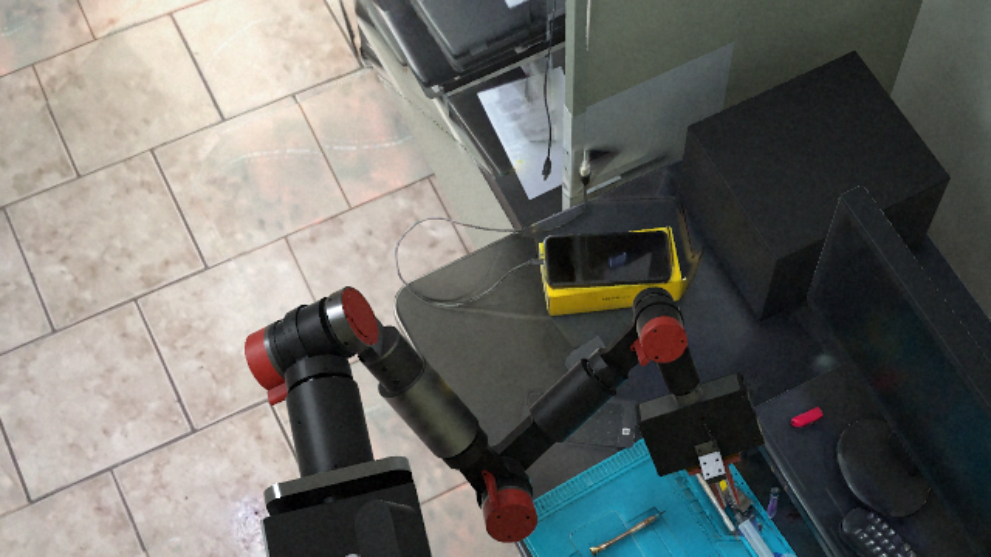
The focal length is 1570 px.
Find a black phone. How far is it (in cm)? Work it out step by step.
Location: (595, 252)
Endpoints: (529, 263), (670, 256)
Size in pixels = sqrt((670 - 529)^2 + (263 - 256)^2) = 141 px
True size: about 20.4 cm
Depth = focal length * true size / size in pixels = 1570 * 20.4 / 141 = 227.1 cm
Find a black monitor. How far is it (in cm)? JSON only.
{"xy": [864, 288], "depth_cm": 187.2}
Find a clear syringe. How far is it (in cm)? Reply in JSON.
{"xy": [740, 523], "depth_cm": 213.6}
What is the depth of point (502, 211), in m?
2.709
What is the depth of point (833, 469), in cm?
207.9
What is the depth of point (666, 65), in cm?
222.4
